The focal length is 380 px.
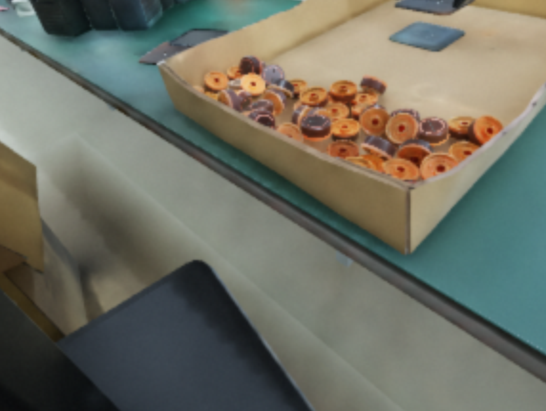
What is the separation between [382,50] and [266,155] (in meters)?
0.254

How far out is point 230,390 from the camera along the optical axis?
0.682 meters

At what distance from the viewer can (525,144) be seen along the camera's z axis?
1.028 feet

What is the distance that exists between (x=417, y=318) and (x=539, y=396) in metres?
0.269

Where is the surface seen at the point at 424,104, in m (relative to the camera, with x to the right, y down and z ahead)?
(0.151, -0.103, 0.363)

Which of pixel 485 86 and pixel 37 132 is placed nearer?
pixel 485 86

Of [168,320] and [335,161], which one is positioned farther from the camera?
[168,320]

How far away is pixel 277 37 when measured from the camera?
471 mm

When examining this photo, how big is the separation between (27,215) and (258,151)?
0.703m

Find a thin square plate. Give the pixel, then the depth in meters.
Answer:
(440,0), 0.433 meters

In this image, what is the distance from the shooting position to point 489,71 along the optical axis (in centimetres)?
39.2

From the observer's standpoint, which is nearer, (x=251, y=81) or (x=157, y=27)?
(x=251, y=81)

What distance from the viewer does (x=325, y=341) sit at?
98.1cm

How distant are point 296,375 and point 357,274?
0.314 m

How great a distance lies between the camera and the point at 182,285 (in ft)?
2.736

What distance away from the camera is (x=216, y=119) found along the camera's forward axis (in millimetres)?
342

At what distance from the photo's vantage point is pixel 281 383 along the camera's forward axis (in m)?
0.684

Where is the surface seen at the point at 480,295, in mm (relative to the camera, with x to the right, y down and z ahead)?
(121, 50, 229)
